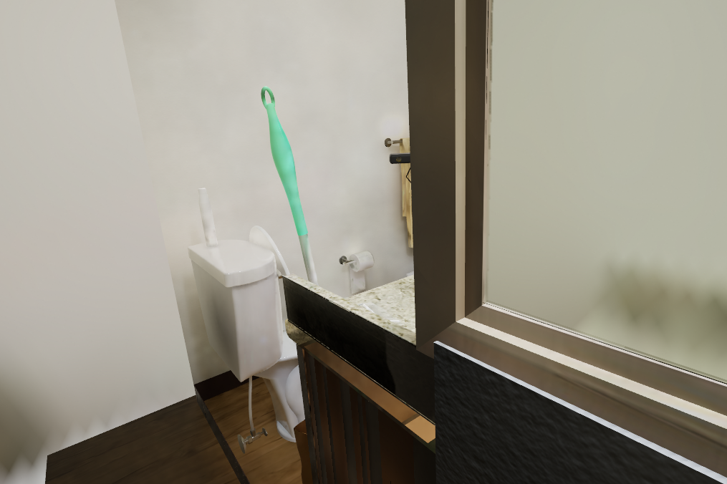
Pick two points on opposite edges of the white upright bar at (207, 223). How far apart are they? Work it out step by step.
Real size ≈ 21.1 cm
Opposite edges: (201, 188), (212, 246)
Size in pixels = √((212 − 201)² + (246 − 188)²) = 59 px
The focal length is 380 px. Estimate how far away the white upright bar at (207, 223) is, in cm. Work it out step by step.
Distance = focal length × real size ÷ size in pixels = 380 × 21.1 ÷ 59 = 135.9 cm
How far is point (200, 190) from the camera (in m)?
1.338
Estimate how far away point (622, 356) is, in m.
0.240
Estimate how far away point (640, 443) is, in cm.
22.6
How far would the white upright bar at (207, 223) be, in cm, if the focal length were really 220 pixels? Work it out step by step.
Distance = focal length × real size ÷ size in pixels = 220 × 21.1 ÷ 59 = 78.7 cm
